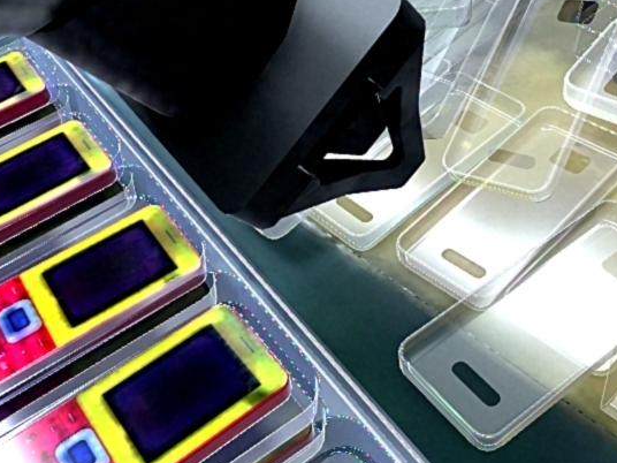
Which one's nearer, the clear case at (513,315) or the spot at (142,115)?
The nearer one is the spot at (142,115).
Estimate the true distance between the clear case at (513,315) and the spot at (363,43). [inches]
Around 7.3 inches, point to point.
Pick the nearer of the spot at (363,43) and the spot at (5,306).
The closer one is the spot at (363,43).
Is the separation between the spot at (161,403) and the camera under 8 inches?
No.
